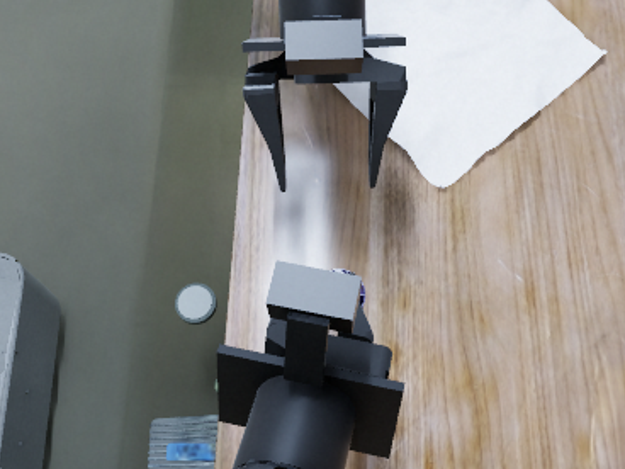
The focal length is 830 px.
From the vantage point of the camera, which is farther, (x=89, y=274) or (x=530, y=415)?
(x=89, y=274)

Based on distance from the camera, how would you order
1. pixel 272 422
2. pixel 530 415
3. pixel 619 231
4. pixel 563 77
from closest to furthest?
pixel 272 422 < pixel 530 415 < pixel 619 231 < pixel 563 77

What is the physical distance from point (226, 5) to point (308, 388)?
1491 millimetres

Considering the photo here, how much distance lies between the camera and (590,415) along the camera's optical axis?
60.8cm

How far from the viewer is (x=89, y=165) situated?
167.6 centimetres

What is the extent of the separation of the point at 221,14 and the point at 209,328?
69.8 centimetres

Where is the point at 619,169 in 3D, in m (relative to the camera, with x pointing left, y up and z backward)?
(-0.252, 0.054, -0.678)

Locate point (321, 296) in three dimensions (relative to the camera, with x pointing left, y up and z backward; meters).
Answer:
(-0.005, -0.029, -0.396)

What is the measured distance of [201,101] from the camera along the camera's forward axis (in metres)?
1.720

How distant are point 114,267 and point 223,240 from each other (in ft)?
0.694

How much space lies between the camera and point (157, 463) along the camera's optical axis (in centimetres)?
109.9

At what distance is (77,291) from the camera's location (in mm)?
1581

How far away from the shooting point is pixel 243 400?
477 millimetres

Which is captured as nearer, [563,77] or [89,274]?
[563,77]

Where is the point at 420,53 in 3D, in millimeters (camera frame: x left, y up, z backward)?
(-94, 158, -720)

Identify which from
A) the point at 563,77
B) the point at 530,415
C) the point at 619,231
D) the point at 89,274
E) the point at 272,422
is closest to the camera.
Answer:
the point at 272,422

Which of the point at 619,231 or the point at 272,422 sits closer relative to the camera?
the point at 272,422

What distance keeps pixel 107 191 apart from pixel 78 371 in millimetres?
357

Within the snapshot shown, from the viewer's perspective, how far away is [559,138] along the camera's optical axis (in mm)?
690

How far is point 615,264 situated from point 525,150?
11.7cm

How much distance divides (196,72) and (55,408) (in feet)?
2.383

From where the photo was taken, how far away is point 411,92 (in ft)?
2.328

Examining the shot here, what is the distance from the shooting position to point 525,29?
0.725 meters
